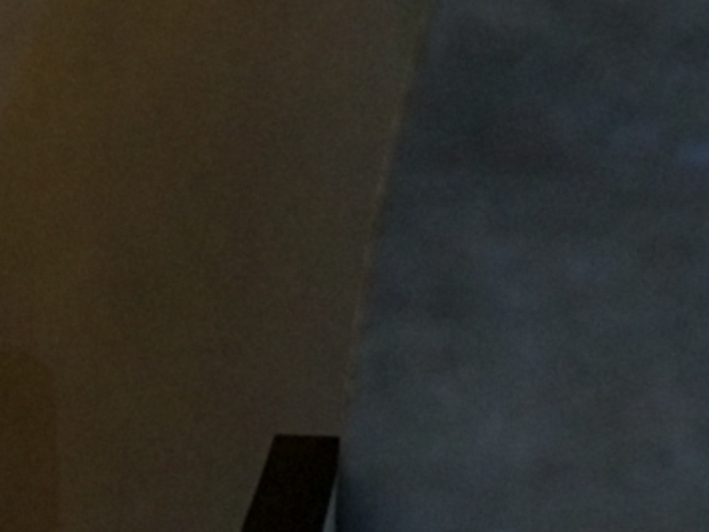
Q: is the spot at (x=420, y=195) further away than 40 centimetres from cam
A. No
B. Yes
A: A
Q: How far is the spot at (x=607, y=55) from me, looking through this camera?
A. 25.4 centimetres
B. 14.1 centimetres
A: B
Q: Tell me the distance from the camera to the spot at (x=655, y=183).
A. 13.7 centimetres
B. 21.3 centimetres
A: A
Q: Range to the spot at (x=677, y=37)?
A. 7.5 centimetres
B. 14.1 centimetres
A: B
Q: Depth of the spot at (x=633, y=39) from the viewer?
A. 14.1 centimetres
B. 30.8 centimetres
A: A
Q: For this image, determine the depth of the spot at (x=553, y=436).
A. 13.7 centimetres
B. 8.2 centimetres
C. 4.9 centimetres
D. 22.9 centimetres
A: A
Q: depth from camera for the spot at (x=531, y=266)
A. 13.7 centimetres
B. 6.3 centimetres
A: A
Q: Please give distance of the spot at (x=531, y=266) from the spot at (x=677, y=37).
A. 2.7 centimetres
B. 5.2 centimetres
A: A
